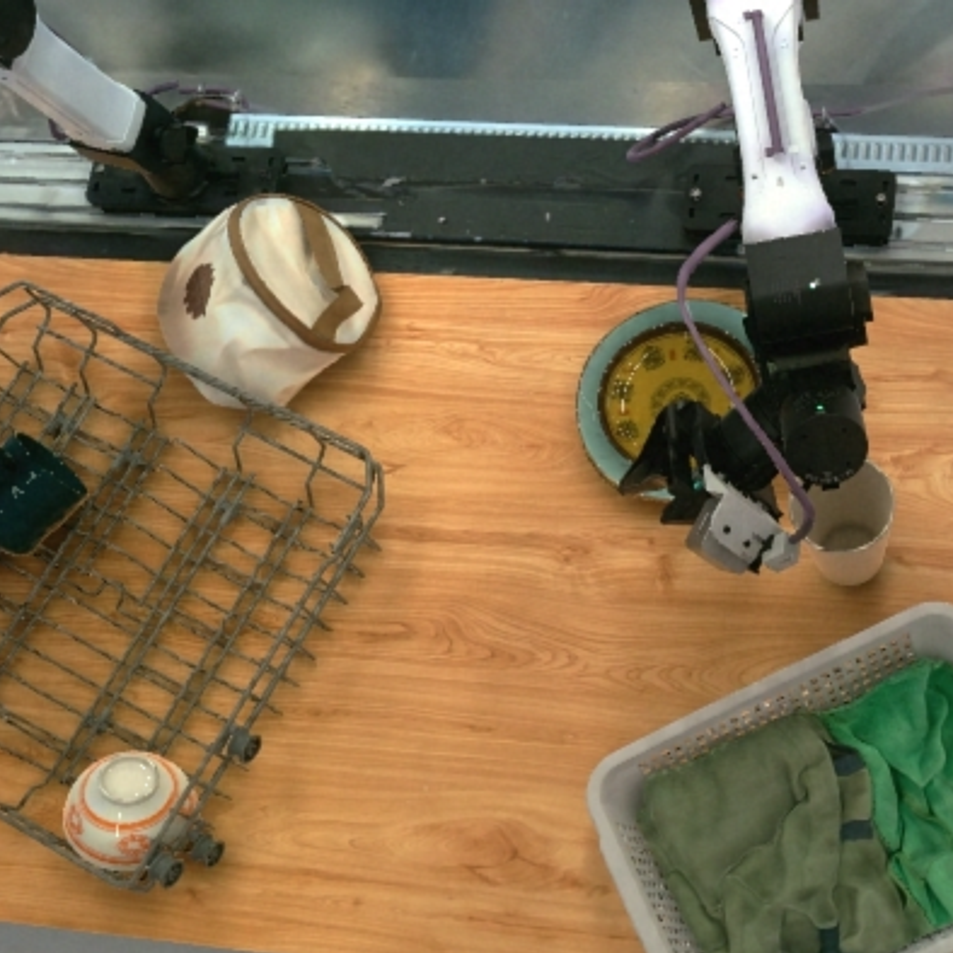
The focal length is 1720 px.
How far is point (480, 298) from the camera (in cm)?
166.5
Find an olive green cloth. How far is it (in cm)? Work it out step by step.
Position in the image: (763, 917)
Opposite edges: (677, 909), (872, 815)
Apparent span = sqrt((872 - 677)^2 + (909 - 815)^2) = 216 px
Physical span ≈ 17.8 cm
Depth = focal length * physical span / apparent span = 1720 * 17.8 / 216 = 141.7 cm
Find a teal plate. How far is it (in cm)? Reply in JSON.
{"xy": [659, 313], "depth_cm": 159.8}
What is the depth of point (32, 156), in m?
1.798
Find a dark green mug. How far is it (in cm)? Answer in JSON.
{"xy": [6, 494], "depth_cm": 155.9}
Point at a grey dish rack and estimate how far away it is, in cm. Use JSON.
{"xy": [170, 874], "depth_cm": 143.8}
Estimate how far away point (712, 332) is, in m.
1.581
